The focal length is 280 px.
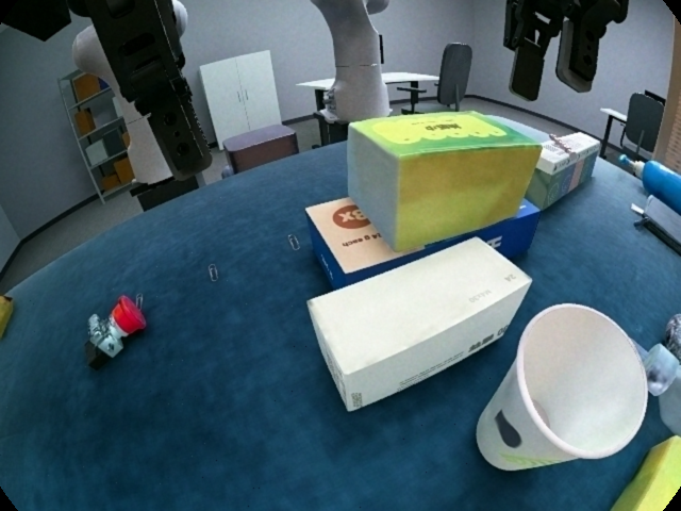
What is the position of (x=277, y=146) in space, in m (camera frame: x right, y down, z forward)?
(-0.147, -0.253, 0.613)

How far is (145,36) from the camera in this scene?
0.264 ft

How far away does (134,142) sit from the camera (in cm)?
44.5

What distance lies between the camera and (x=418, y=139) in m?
0.168

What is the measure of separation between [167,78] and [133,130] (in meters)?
0.526

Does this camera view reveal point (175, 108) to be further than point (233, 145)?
No

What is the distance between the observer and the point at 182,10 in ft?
1.147

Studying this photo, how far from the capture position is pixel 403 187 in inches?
6.33

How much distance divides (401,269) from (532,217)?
0.536 ft

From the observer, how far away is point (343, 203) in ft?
0.830

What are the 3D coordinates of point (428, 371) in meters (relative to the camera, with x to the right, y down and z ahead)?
(0.055, 0.073, 0.162)

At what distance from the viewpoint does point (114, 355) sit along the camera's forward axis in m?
0.194

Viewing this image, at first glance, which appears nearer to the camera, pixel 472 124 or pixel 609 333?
pixel 609 333

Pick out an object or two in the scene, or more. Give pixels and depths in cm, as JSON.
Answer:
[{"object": "white paper cup", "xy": [582, 408], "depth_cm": 10.0}, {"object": "tissue box", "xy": [465, 190], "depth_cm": 17.6}, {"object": "white box", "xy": [382, 334], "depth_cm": 13.2}]

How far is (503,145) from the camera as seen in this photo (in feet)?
0.534

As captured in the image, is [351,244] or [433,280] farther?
[351,244]

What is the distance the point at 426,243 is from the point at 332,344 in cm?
10.5

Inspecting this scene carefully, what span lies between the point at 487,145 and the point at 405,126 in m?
0.064
